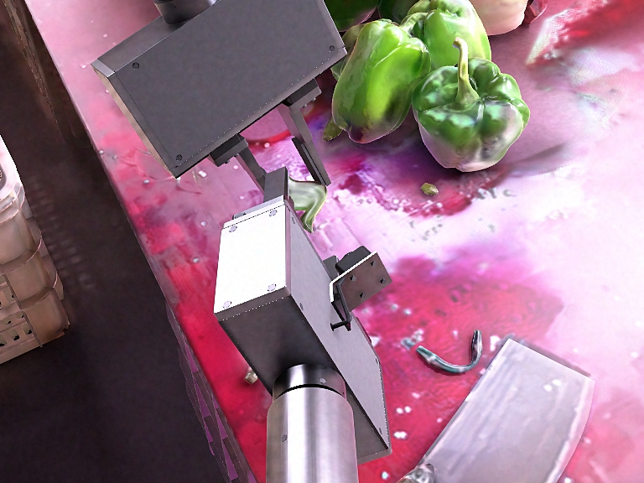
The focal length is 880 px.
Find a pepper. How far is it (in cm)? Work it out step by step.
Position in the image: (389, 89)
Edges: (354, 141), (410, 16)
Size in the image = √((410 - 354)² + (141 - 16)²) = 137 px
Physical size ≈ 12.6 cm
Distance = focal length × physical size / size in the image = 880 × 12.6 / 137 = 80.9 cm
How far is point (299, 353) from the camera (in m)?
0.488
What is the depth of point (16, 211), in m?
0.928
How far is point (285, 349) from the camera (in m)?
0.486
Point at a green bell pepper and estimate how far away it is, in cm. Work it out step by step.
Position in the image: (475, 106)
Edges: (423, 78), (509, 147)
Size in the image = √((509 - 423)² + (147 - 78)²) = 110 px
Physical size ≈ 9.9 cm
Distance = focal length × physical size / size in the image = 880 × 9.9 / 110 = 79.2 cm
